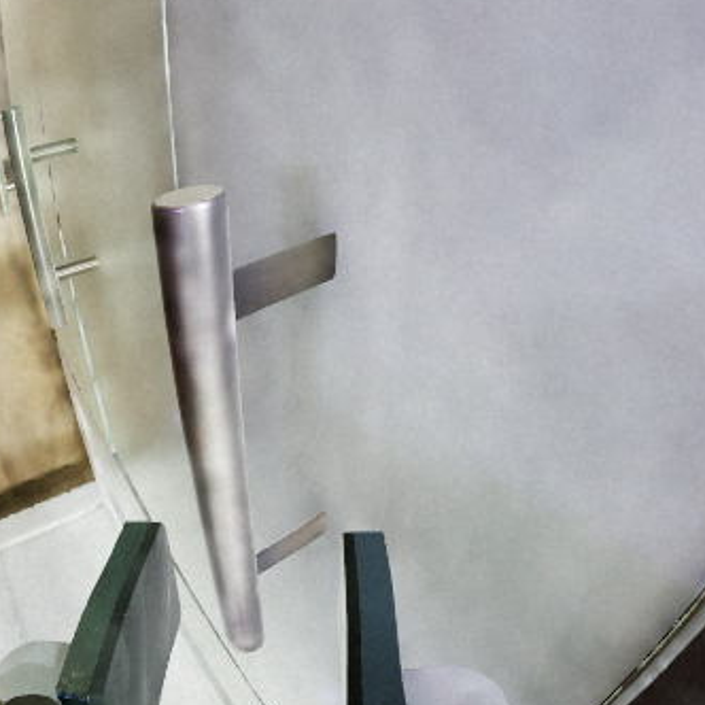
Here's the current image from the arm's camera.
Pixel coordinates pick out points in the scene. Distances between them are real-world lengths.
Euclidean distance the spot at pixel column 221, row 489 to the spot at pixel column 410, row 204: 6.3 centimeters.
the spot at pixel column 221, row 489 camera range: 10.4 centimeters.
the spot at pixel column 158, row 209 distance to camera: 7.6 centimeters.
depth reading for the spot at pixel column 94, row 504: 84.1 centimeters.
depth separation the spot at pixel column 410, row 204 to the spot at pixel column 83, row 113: 15.2 centimeters.
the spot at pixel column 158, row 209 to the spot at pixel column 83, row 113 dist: 21.4 centimeters.
